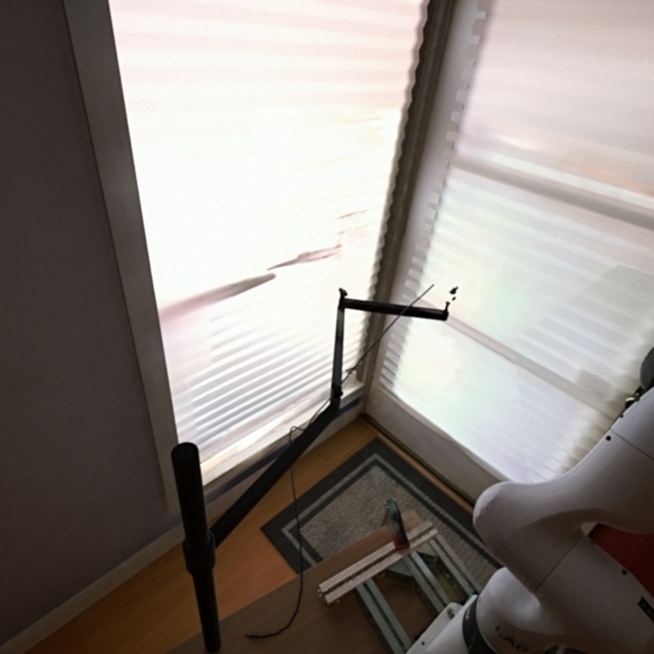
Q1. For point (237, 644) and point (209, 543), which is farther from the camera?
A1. point (237, 644)

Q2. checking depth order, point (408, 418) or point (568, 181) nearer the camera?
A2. Point (568, 181).

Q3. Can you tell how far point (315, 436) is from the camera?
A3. Around 78.9 centimetres.

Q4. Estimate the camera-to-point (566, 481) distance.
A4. The camera is 58.4 centimetres from point (566, 481).

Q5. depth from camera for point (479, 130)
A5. 134.0 centimetres, roughly.

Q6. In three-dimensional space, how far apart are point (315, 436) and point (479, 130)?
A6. Best guess: 110.2 centimetres.

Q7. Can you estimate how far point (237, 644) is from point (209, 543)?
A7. approx 36.4 centimetres

